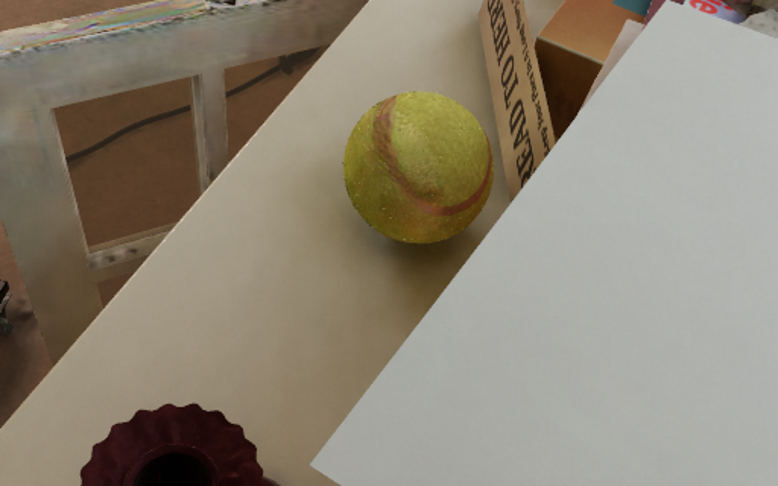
[INFO] the yellow green tennis ball at pixel (392,184) grip opening: 6 centimeters
